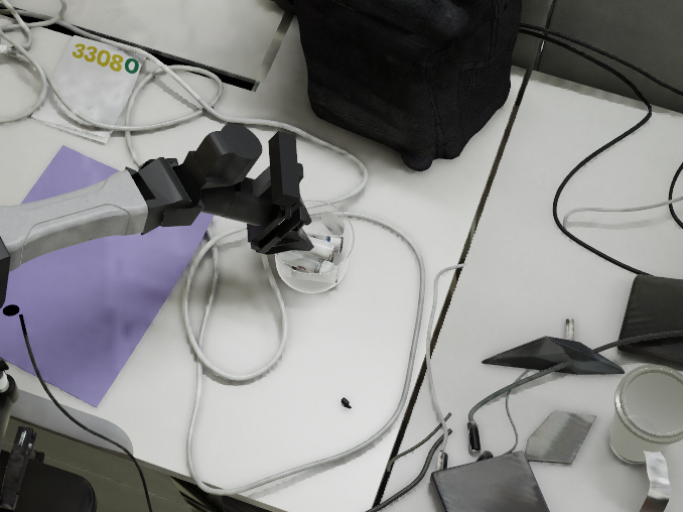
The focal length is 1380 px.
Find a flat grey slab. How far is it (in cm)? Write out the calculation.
Location: (558, 449)
Opposite edges: (532, 434), (584, 441)
Size in pixels = sqrt((584 - 532)^2 + (441 - 434)^2) = 52 px
Real size: about 6.8 cm
Distance from the camera = focal length * real size / size in pixels = 1380 * 6.8 / 52 = 180.5 cm
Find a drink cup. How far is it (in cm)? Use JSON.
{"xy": [649, 430], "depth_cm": 165.2}
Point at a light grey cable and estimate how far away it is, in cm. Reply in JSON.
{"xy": [290, 472], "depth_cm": 175.3}
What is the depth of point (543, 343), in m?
1.807
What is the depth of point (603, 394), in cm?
182.4
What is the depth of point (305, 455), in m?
1.790
